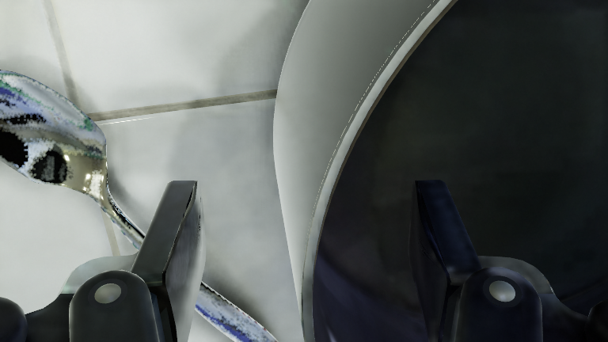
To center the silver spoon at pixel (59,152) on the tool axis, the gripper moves 79 mm left and 11 mm down.
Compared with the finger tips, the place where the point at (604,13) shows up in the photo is higher.
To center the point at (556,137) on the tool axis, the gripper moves 89 mm right and 16 mm down.
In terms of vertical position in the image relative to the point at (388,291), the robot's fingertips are further up.
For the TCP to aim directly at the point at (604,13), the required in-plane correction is 97 mm right and 28 mm up.
